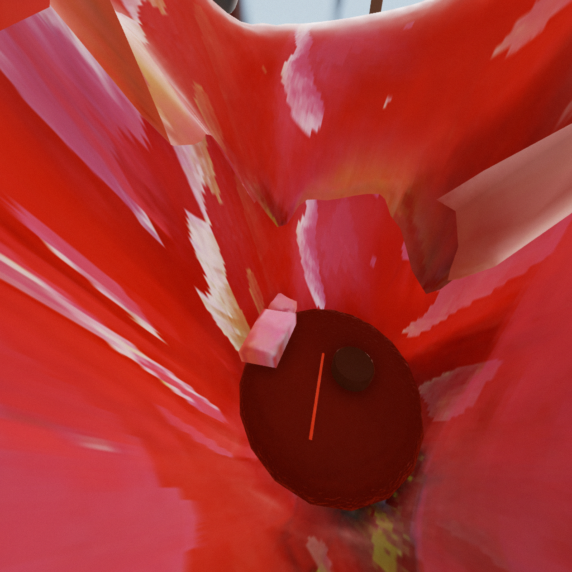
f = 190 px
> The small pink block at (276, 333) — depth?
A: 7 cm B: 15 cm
B
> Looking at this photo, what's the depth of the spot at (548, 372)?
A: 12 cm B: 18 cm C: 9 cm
C
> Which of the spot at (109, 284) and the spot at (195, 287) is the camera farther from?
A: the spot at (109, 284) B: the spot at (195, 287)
B
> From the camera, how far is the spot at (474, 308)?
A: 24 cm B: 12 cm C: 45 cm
B
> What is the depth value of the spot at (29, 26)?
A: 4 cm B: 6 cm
B
